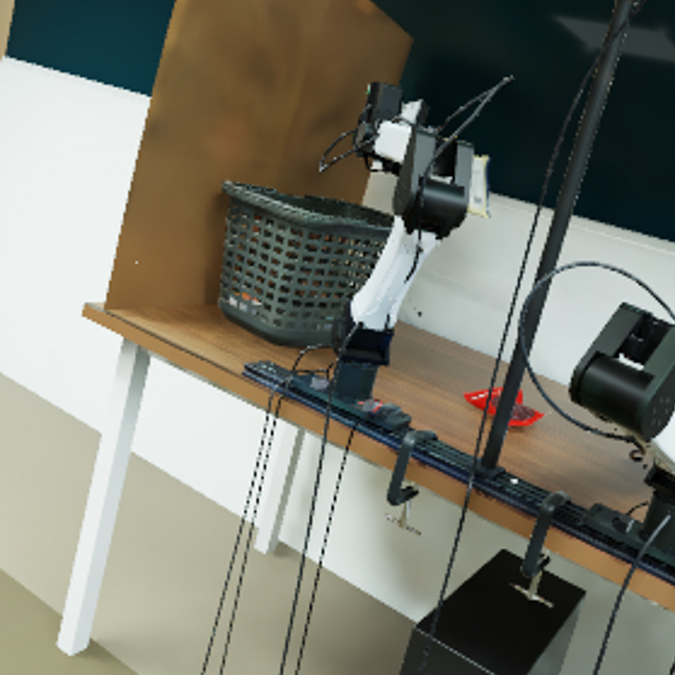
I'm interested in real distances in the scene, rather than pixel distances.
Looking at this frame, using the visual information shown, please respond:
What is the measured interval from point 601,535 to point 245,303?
82.0 cm

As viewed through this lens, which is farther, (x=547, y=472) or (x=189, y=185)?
(x=189, y=185)

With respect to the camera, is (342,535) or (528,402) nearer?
(528,402)

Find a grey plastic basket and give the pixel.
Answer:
(296, 214)

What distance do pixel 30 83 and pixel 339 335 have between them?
217.1cm

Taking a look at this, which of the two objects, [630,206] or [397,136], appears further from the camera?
[630,206]

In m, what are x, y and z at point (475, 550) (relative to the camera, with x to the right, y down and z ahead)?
(0.348, 0.530, 2.021)

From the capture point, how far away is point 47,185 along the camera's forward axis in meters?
2.839

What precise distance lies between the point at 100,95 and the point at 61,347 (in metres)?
0.882

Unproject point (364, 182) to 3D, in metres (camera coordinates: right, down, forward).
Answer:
(0.072, -0.416, 2.094)

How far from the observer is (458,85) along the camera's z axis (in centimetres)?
198.3

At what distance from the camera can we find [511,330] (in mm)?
1918

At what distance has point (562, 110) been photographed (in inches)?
72.44

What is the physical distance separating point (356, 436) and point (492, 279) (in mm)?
851

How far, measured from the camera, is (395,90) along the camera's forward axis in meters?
1.319

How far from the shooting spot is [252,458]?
240.2 cm

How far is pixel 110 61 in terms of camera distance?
267.8 cm

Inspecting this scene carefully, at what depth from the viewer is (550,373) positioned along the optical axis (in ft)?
6.147
